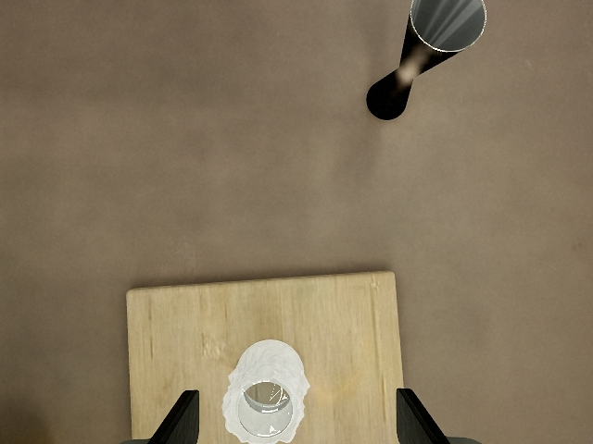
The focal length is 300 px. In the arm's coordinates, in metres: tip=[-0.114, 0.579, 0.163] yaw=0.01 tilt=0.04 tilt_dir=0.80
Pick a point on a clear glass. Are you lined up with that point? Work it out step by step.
Clear glass: at (255, 392)
Where the gripper would land: (293, 320)
Offset right in the picture: about -0.027 m
Offset up in the picture: about -0.036 m
Picture right, in the arm's axes = (cos(yaw), sin(yaw)) = (cos(0.01), sin(0.01)) = (1.000, 0.010)
Picture up, in the arm's axes = (-sin(yaw), cos(yaw)) = (-0.010, 1.000)
Move = offset right * picture right + offset up * picture up = -0.027 * (1.000, 0.010) + (-0.036) * (-0.010, 1.000) = (-0.027, -0.036) m
Goal = tip + move = (-0.114, 0.579) + (-0.027, -0.036) = (-0.141, 0.543) m
Length of the move = sqrt((-0.027)^2 + (-0.036)^2) = 0.045 m
Lined up (within 0.02 m)? 0.045 >= 0.02, so no
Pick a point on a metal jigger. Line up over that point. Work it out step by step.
Metal jigger: at (452, 20)
Where the gripper would land: (293, 320)
Offset right in the picture: about 0.103 m
Offset up in the picture: about 0.217 m
Picture right, in the arm's axes = (cos(yaw), sin(yaw)) = (cos(0.01), sin(0.01)) = (1.000, 0.010)
Picture up, in the arm's axes = (-sin(yaw), cos(yaw)) = (-0.010, 1.000)
Move = offset right * picture right + offset up * picture up = 0.103 * (1.000, 0.010) + 0.217 * (-0.010, 1.000) = (0.101, 0.218) m
Goal = tip + move = (-0.114, 0.579) + (0.101, 0.218) = (-0.013, 0.797) m
Length of the move = sqrt(0.101^2 + 0.218^2) = 0.240 m
Already lined up (within 0.02 m)? 0.240 >= 0.02, so no
